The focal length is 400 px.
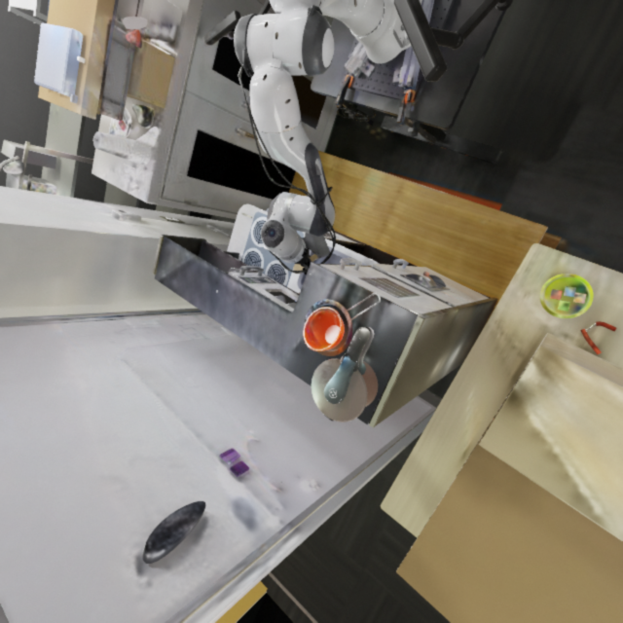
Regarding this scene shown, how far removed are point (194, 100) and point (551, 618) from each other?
1986mm

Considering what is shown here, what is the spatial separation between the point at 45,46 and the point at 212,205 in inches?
31.41

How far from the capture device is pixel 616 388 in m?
0.832

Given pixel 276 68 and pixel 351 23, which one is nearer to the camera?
pixel 276 68

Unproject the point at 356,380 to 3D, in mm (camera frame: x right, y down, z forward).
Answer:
(95, 145, 832)

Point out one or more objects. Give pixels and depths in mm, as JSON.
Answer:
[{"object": "light blue case", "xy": [67, 46], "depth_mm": 1260}]

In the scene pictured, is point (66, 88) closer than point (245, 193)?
Yes

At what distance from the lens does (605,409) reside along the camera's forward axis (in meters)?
0.830

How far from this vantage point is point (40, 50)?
136.1 centimetres

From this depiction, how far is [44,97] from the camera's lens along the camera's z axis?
4.760ft

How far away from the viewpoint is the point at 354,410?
2.757ft

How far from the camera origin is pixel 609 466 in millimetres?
804

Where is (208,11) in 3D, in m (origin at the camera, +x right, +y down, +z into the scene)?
(-0.381, -1.116, 1.468)

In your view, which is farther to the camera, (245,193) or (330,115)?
(330,115)

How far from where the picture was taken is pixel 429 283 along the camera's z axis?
3.873 ft

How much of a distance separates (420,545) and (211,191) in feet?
5.292

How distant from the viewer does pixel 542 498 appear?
0.928m

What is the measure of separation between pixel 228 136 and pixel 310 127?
57.2 cm
